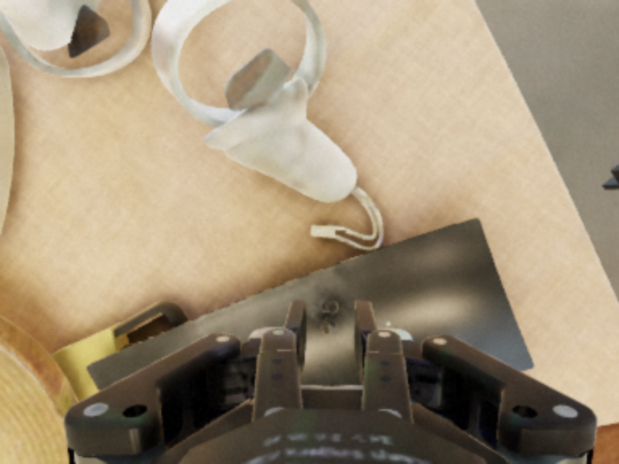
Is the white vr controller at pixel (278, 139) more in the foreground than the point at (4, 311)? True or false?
true

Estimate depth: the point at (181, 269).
about 337 millimeters

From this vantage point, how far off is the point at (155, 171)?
about 333 millimeters

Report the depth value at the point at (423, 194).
about 323 millimeters

